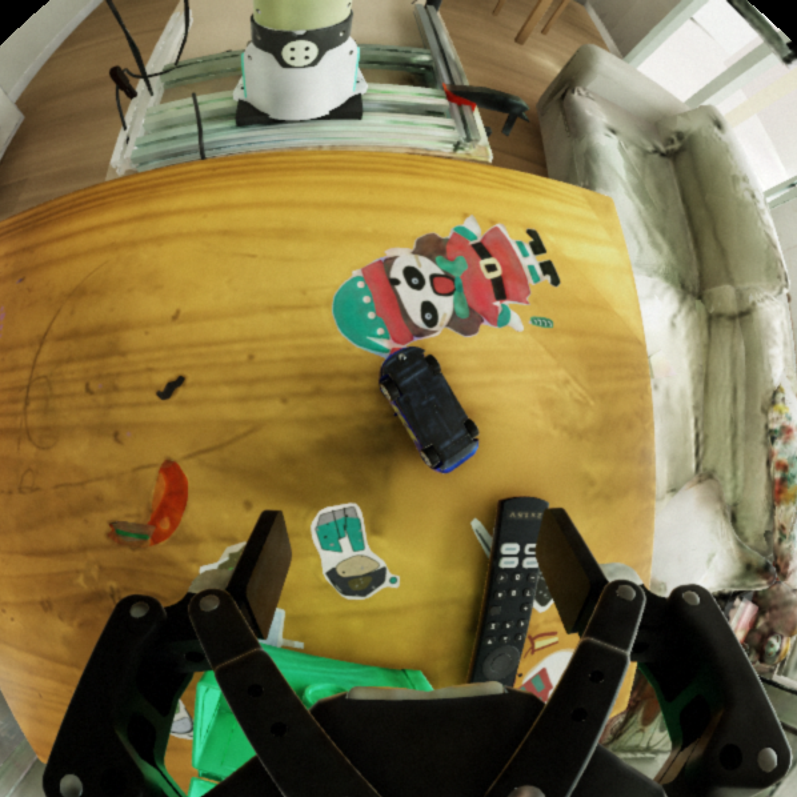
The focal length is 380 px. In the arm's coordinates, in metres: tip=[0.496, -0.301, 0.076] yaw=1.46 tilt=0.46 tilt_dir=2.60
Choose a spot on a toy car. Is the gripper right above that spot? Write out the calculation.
Toy car: at (415, 397)
Spot straight below the gripper: (376, 481)
Offset right in the picture ≈ 0.017 m
Offset up in the picture ≈ 0.047 m
Picture right, in the arm's axes = (cos(yaw), sin(yaw)) = (cos(1.46), sin(1.46)) = (0.111, 0.994)
Picture up, in the arm's axes = (-sin(yaw), cos(yaw)) = (-0.994, 0.111)
Move = offset right × picture right + offset up × picture up = 0.017 × (0.111, 0.994) + 0.047 × (-0.994, 0.111) = (-0.045, 0.022) m
New position = tip + move = (0.496, -0.301) + (-0.045, 0.022) = (0.451, -0.279) m
Length of the move = √((-0.045)² + 0.022²) = 0.050 m
Lined up (within 0.02 m)? 0.050 ≥ 0.02, so no
